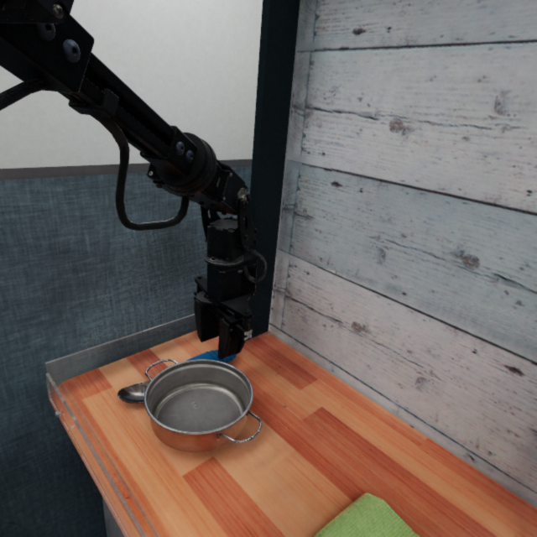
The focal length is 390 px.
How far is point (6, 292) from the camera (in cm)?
38.2
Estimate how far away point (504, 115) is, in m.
0.271
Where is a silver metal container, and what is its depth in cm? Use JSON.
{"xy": [184, 404], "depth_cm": 38.4}
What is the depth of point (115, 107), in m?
0.207
